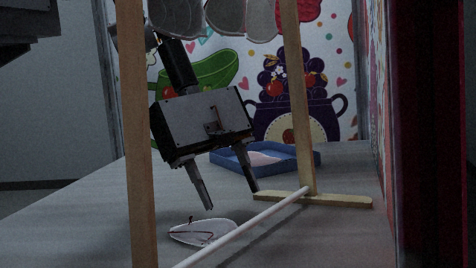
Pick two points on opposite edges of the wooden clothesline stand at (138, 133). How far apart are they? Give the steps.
True size ≈ 3.0 cm
Edges: (123, 134), (150, 133)
Apparent size = √((150 - 123)² + (134 - 133)²) = 27 px
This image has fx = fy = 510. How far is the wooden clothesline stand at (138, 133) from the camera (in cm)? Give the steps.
Depth = focal length × true size / apparent size = 510 × 3.0 / 27 = 56.7 cm
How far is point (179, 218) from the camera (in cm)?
88.9
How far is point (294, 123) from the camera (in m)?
0.879
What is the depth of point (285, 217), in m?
0.843
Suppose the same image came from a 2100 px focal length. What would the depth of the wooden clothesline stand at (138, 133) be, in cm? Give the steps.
Depth = focal length × true size / apparent size = 2100 × 3.0 / 27 = 233.3 cm
